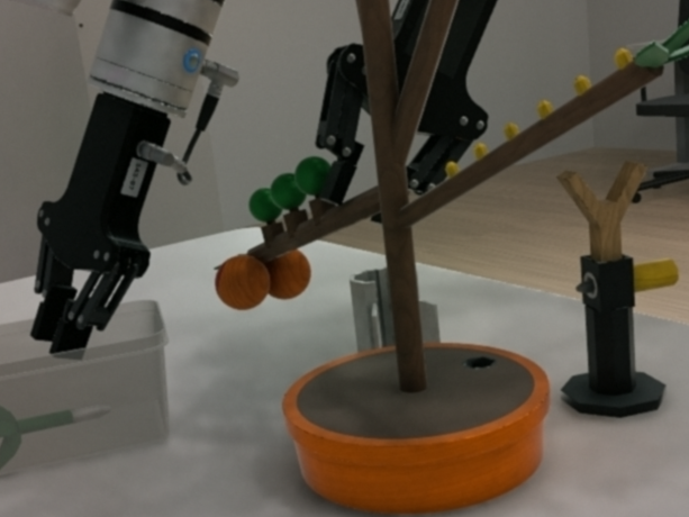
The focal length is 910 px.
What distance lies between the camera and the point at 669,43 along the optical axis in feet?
0.956

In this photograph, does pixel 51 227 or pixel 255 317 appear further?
pixel 255 317

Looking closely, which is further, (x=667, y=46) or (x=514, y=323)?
(x=514, y=323)

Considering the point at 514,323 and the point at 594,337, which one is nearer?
the point at 594,337

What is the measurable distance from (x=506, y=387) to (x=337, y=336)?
0.774 feet

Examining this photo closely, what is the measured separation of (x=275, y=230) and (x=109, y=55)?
14.7cm

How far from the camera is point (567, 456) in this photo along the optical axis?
0.443m

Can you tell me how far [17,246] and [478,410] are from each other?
66.32 inches

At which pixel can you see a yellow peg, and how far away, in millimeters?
(649, 281), 486 millimeters

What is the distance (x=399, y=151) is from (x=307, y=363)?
9.22 inches

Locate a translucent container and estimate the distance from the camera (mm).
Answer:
[35, 426], 487 mm

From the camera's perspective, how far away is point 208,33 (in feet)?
1.618

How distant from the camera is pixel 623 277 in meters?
0.478

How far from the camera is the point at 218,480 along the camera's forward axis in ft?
1.505

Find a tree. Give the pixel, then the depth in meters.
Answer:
(479, 429), 0.398 meters

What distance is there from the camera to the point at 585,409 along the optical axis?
1.592 ft

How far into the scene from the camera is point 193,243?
3.468 feet

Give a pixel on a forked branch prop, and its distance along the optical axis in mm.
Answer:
[605, 232], 475 mm

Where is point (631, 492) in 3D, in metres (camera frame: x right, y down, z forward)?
(0.126, 0.103, 0.403)

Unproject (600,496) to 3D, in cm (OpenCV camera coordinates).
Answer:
(11.3, 10.5, 40.3)

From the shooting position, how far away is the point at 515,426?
403 millimetres
